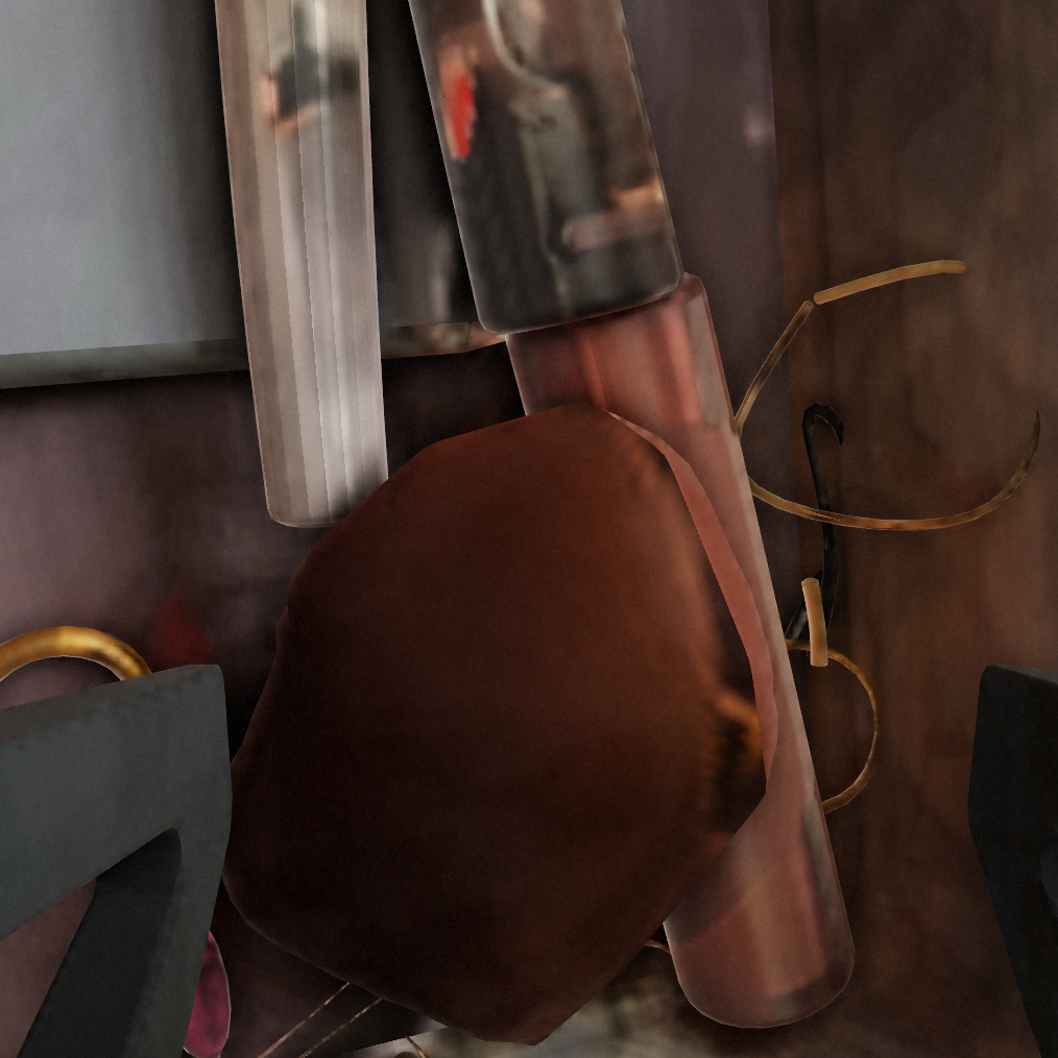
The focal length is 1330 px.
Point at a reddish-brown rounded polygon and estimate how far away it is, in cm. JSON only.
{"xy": [523, 647], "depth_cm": 10.6}
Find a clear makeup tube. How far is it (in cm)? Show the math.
Pixel: (282, 186)
Edge pixels: (221, 88), (368, 77)
Apparent size = sqrt((368 - 221)^2 + (88 - 77)^2) = 147 px
True size ≈ 1.2 cm
Distance = focal length * true size / apparent size = 1330 * 1.2 / 147 = 10.9 cm
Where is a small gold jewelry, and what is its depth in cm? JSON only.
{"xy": [819, 651], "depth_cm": 14.3}
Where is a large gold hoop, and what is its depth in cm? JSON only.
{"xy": [879, 524], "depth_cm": 13.9}
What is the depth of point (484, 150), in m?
0.114
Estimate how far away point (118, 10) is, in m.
0.117
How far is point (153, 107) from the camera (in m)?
0.118
